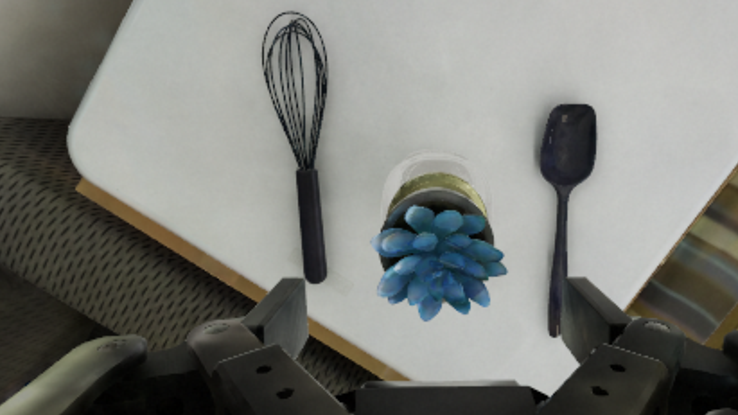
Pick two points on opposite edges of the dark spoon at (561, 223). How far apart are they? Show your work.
Actual span: about 24.7 cm
Edge pixels: (551, 337), (572, 104)
Span in pixels = sqrt((572 - 551)^2 + (337 - 104)^2) = 234 px
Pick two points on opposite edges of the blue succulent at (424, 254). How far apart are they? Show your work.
Actual span: about 6.0 cm
Edge pixels: (380, 263), (493, 242)
Span in pixels = sqrt((493 - 380)^2 + (263 - 242)^2) = 115 px
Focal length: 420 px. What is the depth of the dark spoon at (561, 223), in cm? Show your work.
Depth = focal length * actual span / span in pixels = 420 * 24.7 / 234 = 44.3 cm
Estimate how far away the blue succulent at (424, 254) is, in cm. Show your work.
Depth = focal length * actual span / span in pixels = 420 * 6.0 / 115 = 21.9 cm
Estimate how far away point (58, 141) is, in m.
0.607
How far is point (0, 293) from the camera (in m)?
0.501
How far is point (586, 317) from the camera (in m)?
0.117
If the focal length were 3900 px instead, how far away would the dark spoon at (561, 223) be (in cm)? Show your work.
Depth = focal length * actual span / span in pixels = 3900 * 24.7 / 234 = 411.7 cm
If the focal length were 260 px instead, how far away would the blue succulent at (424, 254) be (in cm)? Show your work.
Depth = focal length * actual span / span in pixels = 260 * 6.0 / 115 = 13.6 cm
